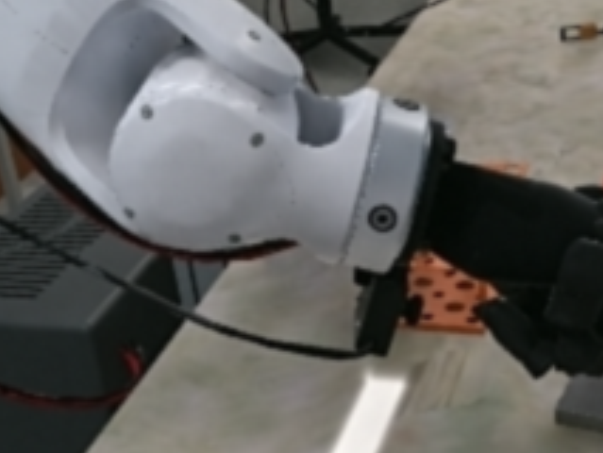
The z-distance from the camera to the spot at pixel (32,409) is 122.2cm.
In camera coordinates, the spot at pixel (409,75) has a depth of 145.9cm.
The spot at pixel (394,171) lies at roughly 46.9cm from the camera.
The spot at pixel (400,162) sits 47.0cm from the camera.
Between the spot at pixel (137,15) and the spot at pixel (448,35), the lens is nearest to the spot at pixel (137,15).
In this image, the depth of the spot at pixel (157,366) is roughly 88.3cm.
